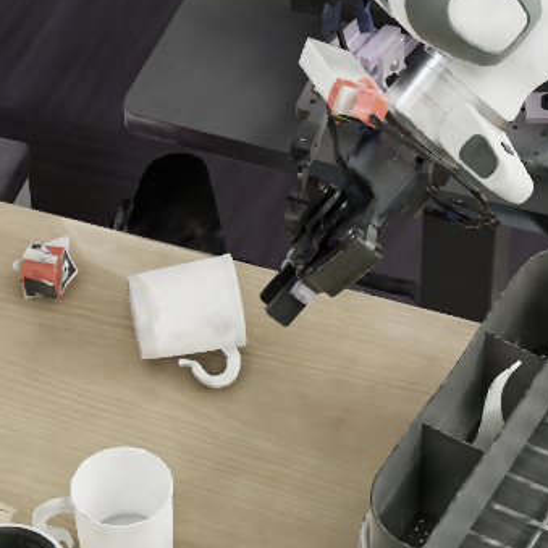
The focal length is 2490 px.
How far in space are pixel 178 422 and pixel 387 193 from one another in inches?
9.35

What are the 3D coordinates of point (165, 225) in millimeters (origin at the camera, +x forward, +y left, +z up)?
(2397, 104, 47)

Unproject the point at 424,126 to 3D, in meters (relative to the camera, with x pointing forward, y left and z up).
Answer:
(1.833, -0.111, 0.108)

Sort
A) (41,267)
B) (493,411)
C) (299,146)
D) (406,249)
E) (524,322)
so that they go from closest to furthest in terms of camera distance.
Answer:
(493,411) → (524,322) → (41,267) → (299,146) → (406,249)

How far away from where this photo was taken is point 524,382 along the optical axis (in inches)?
69.34

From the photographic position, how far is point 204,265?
1911mm

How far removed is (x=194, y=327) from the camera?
6.217 ft

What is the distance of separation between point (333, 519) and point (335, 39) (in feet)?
1.71

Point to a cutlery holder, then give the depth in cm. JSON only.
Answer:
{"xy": [442, 488], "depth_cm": 172.6}

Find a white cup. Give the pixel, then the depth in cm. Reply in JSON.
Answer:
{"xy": [105, 498], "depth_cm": 179.8}

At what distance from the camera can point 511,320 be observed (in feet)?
5.91

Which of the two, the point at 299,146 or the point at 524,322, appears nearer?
the point at 524,322

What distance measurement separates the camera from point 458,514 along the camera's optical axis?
167.4cm

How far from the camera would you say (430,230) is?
7.502 ft

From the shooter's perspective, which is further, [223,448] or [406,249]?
[406,249]

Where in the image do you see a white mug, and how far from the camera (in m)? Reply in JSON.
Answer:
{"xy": [181, 309], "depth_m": 1.892}

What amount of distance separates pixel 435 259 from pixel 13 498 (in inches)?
23.97

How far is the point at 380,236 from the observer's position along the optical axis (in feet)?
10.19

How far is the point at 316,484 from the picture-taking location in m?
1.85

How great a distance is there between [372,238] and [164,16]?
161.7 centimetres
